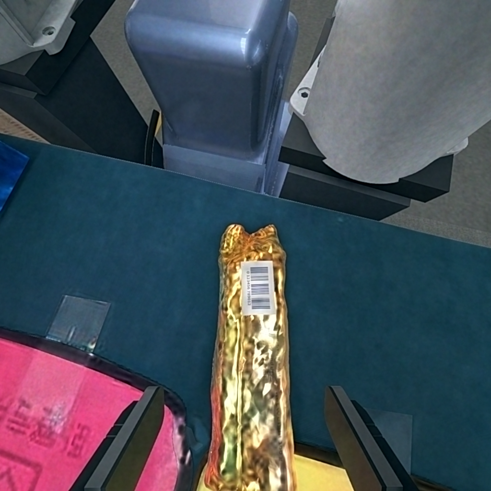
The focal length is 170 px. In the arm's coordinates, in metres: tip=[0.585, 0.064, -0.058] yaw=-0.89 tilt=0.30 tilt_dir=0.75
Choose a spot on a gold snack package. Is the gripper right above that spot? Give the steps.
Gold snack package: at (257, 283)
Going straight down, the gripper lands at: (245, 374)
Gap right in the image ≈ 0.009 m
Gap up in the image ≈ 0.059 m
Image right, in the arm's axes = (cos(yaw), sin(yaw)) = (cos(-0.89), sin(-0.89)) = (0.629, -0.777)
Image up, in the arm's axes = (-sin(yaw), cos(yaw)) = (0.777, 0.629)
Move = gap right · image right + gap up · image up = 0.009 · (0.629, -0.777) + 0.059 · (0.777, 0.629) = (0.052, 0.030) m
Goal = tip + move = (0.585, 0.064) + (0.052, 0.030) = (0.637, 0.094) m
Length of the move = √(0.052² + 0.030²) = 0.060 m
Lined up (within 0.02 m)? 0.060 ≥ 0.02, so no
